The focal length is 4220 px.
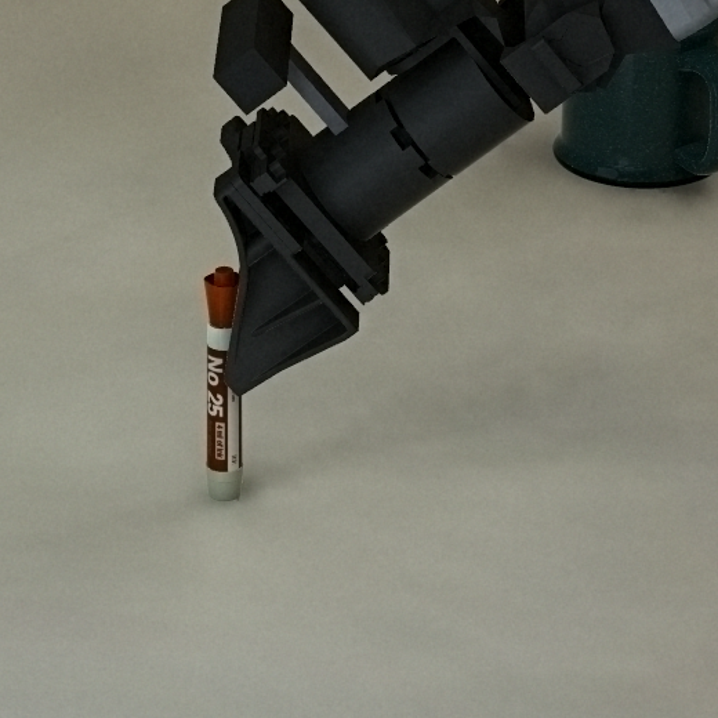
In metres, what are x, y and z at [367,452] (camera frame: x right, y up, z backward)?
(0.005, -0.049, -2.202)

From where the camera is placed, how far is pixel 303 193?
6.687ft

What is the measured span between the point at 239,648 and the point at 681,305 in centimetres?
45.5

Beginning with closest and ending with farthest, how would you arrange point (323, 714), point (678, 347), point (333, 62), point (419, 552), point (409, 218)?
point (323, 714) < point (419, 552) < point (678, 347) < point (409, 218) < point (333, 62)

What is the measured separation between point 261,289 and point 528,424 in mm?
221

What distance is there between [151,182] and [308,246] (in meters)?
0.409

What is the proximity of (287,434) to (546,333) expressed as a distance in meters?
0.189

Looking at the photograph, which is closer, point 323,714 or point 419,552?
point 323,714

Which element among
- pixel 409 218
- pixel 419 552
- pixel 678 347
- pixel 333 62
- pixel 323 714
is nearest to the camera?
pixel 323 714

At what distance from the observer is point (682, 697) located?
1.982 m

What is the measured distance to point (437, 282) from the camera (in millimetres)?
2390

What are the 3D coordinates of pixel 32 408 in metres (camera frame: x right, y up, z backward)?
(-0.174, -0.026, -2.242)

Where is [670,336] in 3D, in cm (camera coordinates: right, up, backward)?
(17.2, 1.3, -233.1)

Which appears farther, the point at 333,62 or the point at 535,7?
the point at 333,62

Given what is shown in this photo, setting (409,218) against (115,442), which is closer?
(115,442)

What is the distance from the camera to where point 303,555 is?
2101 millimetres

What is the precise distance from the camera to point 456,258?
2.419 m

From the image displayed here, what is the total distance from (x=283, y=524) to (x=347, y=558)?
4.8 cm

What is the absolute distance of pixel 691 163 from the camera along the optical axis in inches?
98.41

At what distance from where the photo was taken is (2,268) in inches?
94.45

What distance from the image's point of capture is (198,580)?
2077 mm

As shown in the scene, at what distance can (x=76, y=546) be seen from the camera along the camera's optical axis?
2106mm

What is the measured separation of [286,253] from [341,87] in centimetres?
61.3
